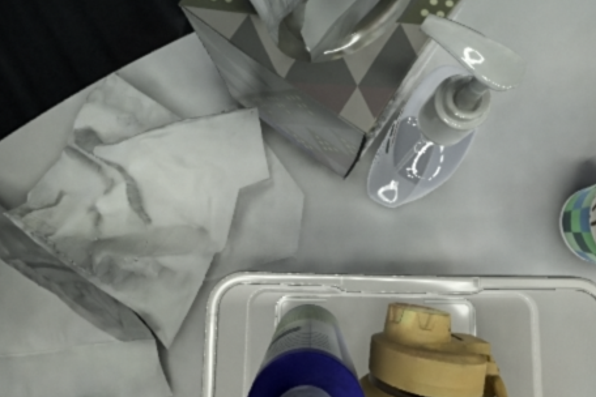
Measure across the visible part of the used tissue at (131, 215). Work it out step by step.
Real span ~ 14.2 cm
Edges: (86, 279), (203, 116)
Span in the image = sqrt((203 - 86)**2 + (279 - 116)**2) = 201 px
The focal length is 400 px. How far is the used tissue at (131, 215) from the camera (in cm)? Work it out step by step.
Depth = focal length * real span / span in the image = 400 * 14.2 / 201 = 28.3 cm
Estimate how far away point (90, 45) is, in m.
1.094
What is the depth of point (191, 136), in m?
0.280
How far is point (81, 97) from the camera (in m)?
0.329
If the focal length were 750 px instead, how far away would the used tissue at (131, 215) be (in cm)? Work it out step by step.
Depth = focal length * real span / span in the image = 750 * 14.2 / 201 = 53.0 cm
